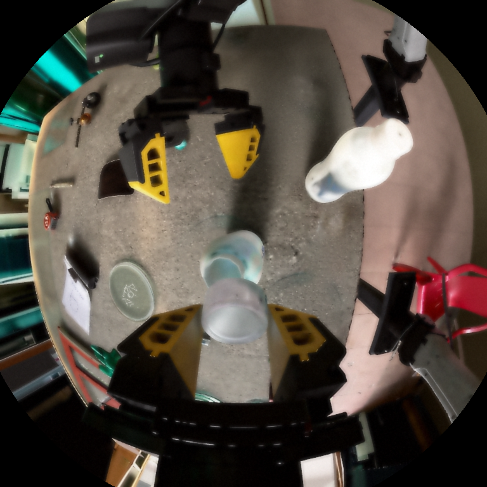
Aligning the claw with the white plastic bottle at (333,178) in the tool frame takes 10.8 cm to the right and 8.6 cm up.
The distance separating the clear glass disc at (128,281) from the fingertips is 35.6 cm.
The white plastic bottle at (333,178) appears at a camera distance of 19.0 cm.
